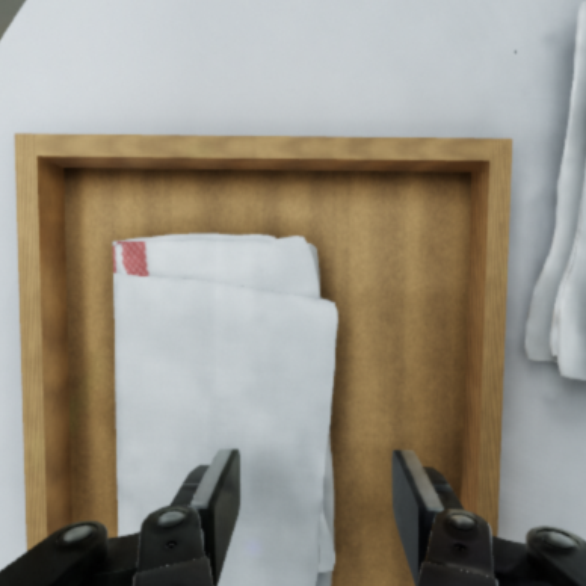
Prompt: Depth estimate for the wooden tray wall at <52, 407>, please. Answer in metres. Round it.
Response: It's roughly 0.17 metres from the lens.

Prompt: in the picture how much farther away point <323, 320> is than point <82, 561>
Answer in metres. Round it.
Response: Point <323, 320> is farther by 0.08 metres.

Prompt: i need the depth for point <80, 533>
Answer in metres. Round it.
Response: Somewhere near 0.09 metres.

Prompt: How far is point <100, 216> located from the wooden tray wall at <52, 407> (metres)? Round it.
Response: Somewhere around 0.08 metres.

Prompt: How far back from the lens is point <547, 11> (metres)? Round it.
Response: Roughly 0.17 metres.

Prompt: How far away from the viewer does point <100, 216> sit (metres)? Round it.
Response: 0.18 metres or so.

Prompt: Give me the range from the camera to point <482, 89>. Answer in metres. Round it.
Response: The camera is 0.17 metres from point <482, 89>.

